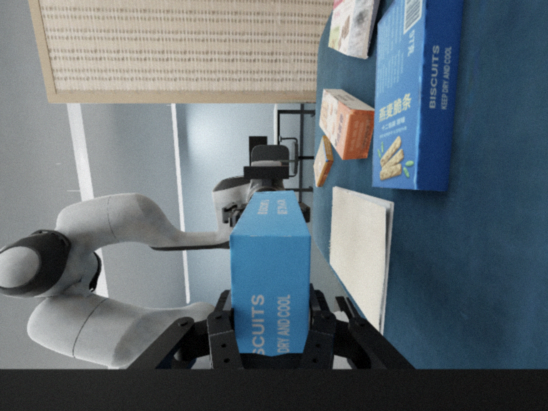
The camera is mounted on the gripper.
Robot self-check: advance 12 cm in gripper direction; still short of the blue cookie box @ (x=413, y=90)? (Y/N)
N
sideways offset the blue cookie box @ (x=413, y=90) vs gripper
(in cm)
14.0 cm right
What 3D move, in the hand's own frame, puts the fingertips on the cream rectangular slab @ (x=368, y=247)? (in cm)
16.5 cm right / 4.7 cm down / 23.0 cm forward
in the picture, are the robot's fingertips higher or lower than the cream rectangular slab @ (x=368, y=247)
lower
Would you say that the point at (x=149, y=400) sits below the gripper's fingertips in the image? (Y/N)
Y
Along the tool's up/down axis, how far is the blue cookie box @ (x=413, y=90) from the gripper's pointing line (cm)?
17.0 cm up
